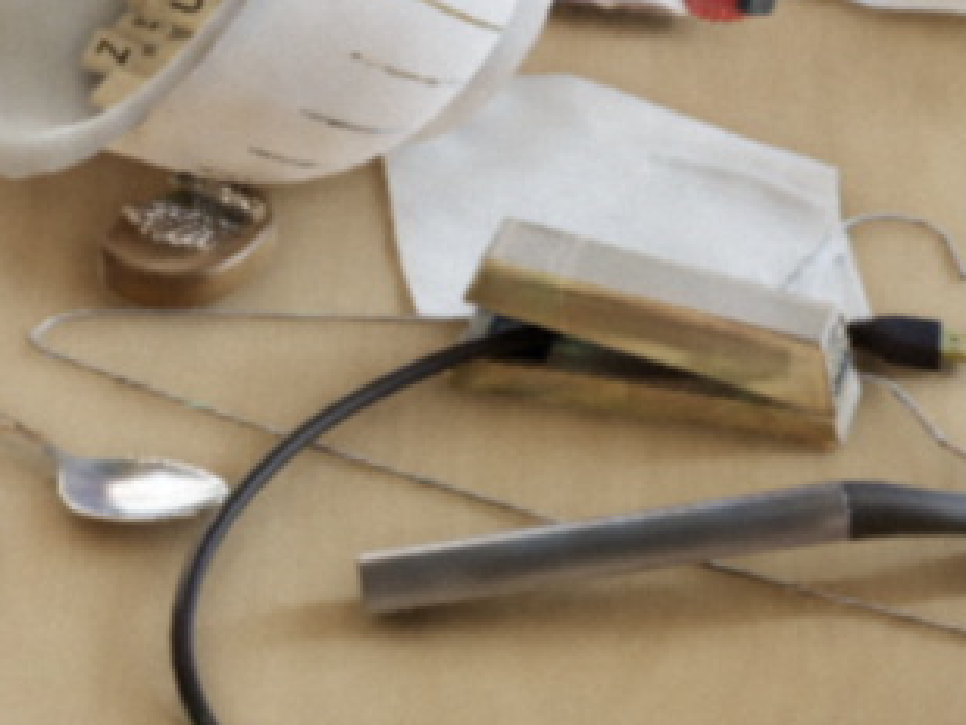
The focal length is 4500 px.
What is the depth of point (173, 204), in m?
1.611
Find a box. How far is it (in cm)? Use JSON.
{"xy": [720, 329], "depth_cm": 151.8}
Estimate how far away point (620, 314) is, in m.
1.524
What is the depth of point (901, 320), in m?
1.568
